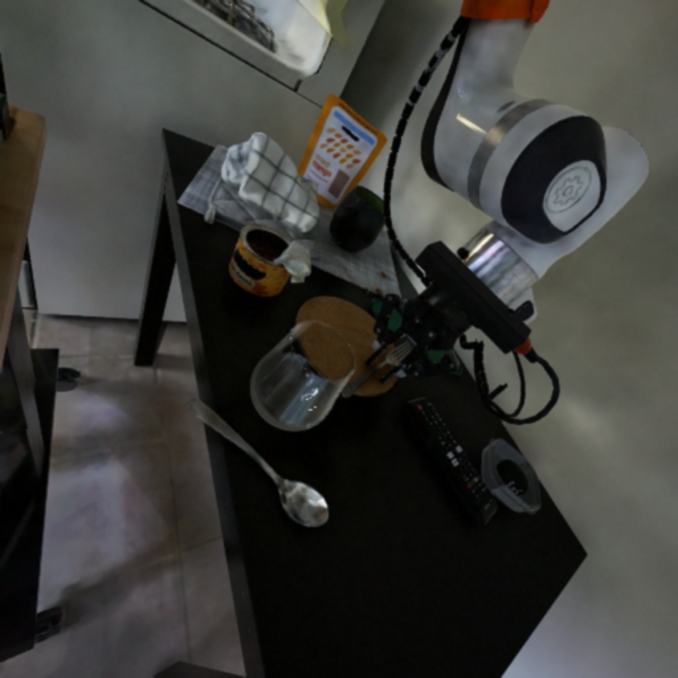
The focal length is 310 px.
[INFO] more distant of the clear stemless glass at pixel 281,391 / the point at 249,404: the point at 249,404
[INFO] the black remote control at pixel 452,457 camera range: 16.5 inches
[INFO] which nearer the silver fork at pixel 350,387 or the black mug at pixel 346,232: the silver fork
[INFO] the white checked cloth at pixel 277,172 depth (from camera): 22.1 inches
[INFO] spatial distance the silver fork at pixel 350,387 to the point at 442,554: 8.4 inches
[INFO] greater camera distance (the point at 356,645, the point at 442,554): the point at 442,554
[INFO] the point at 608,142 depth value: 10.4 inches
